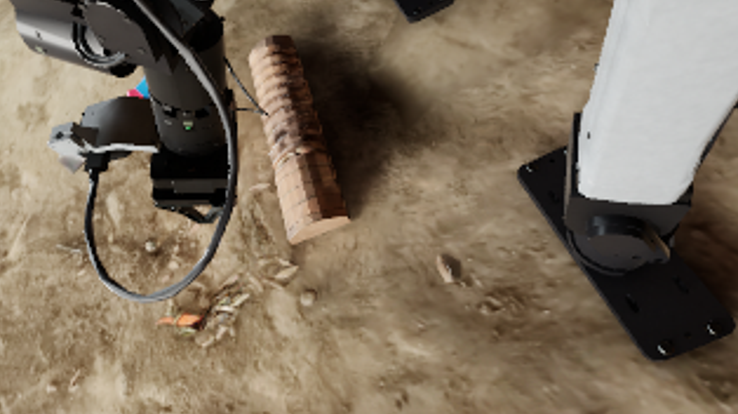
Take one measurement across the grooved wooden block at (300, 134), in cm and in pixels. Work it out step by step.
Actual size: about 7.3 cm
Opposite edges: (268, 144), (321, 128)
Apparent size = sqrt((321 - 268)^2 + (144 - 128)^2) = 55 px
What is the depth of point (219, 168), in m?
0.345
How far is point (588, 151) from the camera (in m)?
0.244
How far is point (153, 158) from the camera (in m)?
0.342
